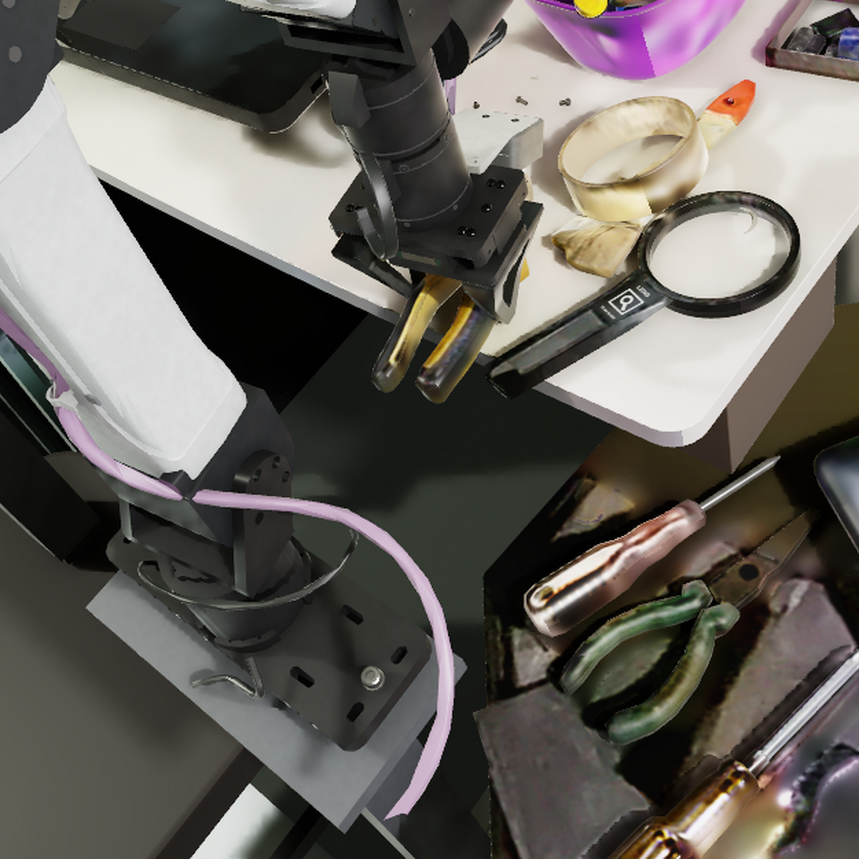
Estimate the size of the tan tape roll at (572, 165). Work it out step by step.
True span ≈ 8.8 cm
Edge pixels: (566, 186), (700, 132)
Apparent span = √((700 - 566)² + (186 - 132)²) = 144 px
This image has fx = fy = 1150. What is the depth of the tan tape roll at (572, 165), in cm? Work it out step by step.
Depth = focal length · true span / apparent span = 1150 · 8.8 / 144 = 70.3 cm
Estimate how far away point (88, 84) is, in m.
1.03
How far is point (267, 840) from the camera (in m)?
1.36
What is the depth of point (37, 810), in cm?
99.5
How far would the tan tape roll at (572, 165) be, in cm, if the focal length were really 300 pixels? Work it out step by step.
Depth = focal length · true span / apparent span = 300 · 8.8 / 144 = 18.3 cm
